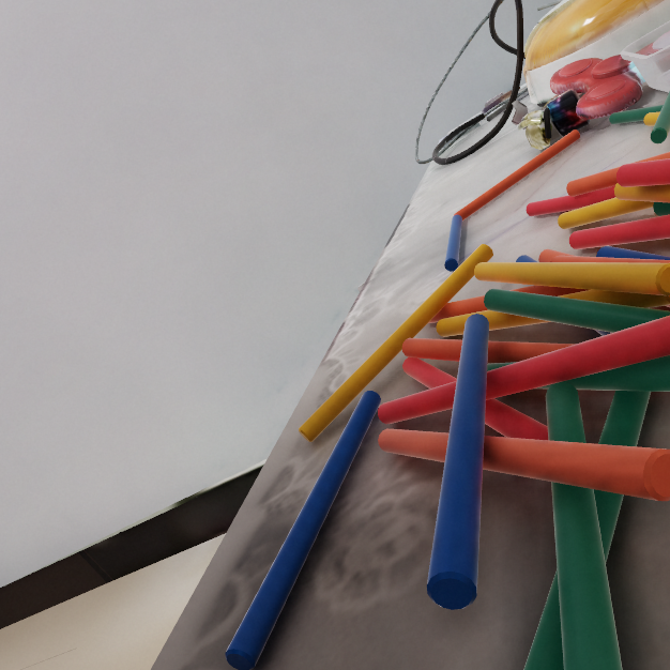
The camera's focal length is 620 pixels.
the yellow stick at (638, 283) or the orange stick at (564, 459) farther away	yellow stick
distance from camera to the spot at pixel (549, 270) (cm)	12.3
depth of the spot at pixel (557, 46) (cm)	41.7
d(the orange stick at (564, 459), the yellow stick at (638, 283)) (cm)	4.3
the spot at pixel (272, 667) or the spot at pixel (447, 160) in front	spot at pixel (272, 667)
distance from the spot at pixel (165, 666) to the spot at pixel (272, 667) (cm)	2.8
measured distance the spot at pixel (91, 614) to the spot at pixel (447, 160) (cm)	133.6
